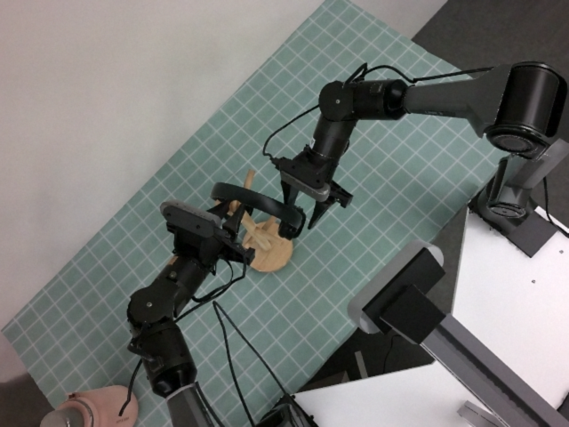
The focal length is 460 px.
Give the 3D distance separating the black headphones at (235, 192) and the spot at pixel (256, 103). (in centimeters) Tell me briefly.
It's about 45.8 cm.

Estimate the real-world distance between the spot at pixel (144, 230) and the spot at pixel (242, 384). (in centimeters) Tell me briefly.
Approximately 43.0 cm.

Guess how far the black headphones at (235, 192) is from the lens. (in centimeters) Tell me briefly.
It's roughly 76.4 cm from the lens.

Camera distance of the spot at pixel (144, 230) in centimeters? Tell me briefly.
The depth is 111.1 cm.

I need to know: is the spot at pixel (27, 141) nearer the camera than the spot at pixel (241, 239) is? (yes/no)
Yes.

